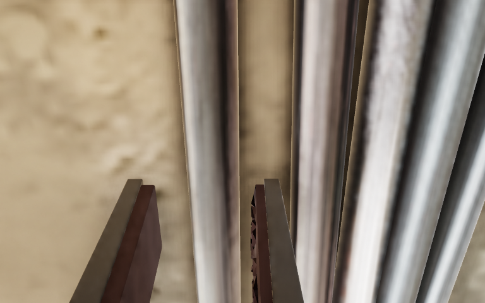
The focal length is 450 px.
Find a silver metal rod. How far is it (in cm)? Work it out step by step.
Position in the image: (215, 124)
Edges: (185, 152), (239, 150)
Size in pixels = sqrt((239 - 185)^2 + (152 - 150)^2) = 54 px
True size: about 1.2 cm
Distance from the camera = focal length * true size / size in pixels = 450 * 1.2 / 54 = 10.0 cm
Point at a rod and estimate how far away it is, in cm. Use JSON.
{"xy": [449, 83], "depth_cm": 8.8}
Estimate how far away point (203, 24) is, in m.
0.083
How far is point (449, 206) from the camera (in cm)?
10.8
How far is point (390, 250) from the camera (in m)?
0.113
